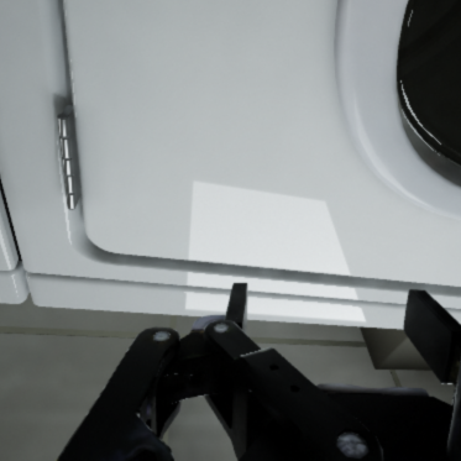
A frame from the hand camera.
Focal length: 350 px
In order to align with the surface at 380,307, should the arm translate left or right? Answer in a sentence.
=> The lateral correction needed for the surface at 380,307 is to the right.
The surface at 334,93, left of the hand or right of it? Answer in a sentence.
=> To line up with the surface at 334,93, the gripper must shift right.
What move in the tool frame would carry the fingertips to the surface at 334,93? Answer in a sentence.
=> It's 1.1 cm right, 10.0 cm up and 5.5 cm forward in the gripper's frame.
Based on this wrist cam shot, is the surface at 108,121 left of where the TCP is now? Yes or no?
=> yes
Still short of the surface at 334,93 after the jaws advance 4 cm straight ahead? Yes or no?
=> yes
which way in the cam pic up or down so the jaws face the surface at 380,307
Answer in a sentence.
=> To line up on the surface at 380,307, the camera view shows the gripper should go down.
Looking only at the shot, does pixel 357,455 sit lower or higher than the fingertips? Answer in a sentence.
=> In the shot, pixel 357,455 appears lower than the fingertips.
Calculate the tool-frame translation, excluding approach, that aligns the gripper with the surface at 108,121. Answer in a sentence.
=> It's 11.7 cm left and 8.4 cm up in the gripper's frame.
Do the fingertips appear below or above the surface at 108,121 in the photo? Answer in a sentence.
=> The fingertips appear below the surface at 108,121 in the photo.
